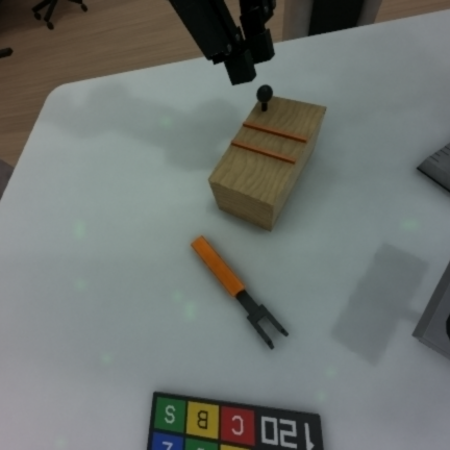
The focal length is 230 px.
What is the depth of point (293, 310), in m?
0.184
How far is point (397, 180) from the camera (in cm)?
20.5
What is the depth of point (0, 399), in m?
0.210
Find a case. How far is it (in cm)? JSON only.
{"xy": [257, 167], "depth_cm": 17.9}
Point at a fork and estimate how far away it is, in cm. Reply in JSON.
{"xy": [231, 284], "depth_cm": 18.9}
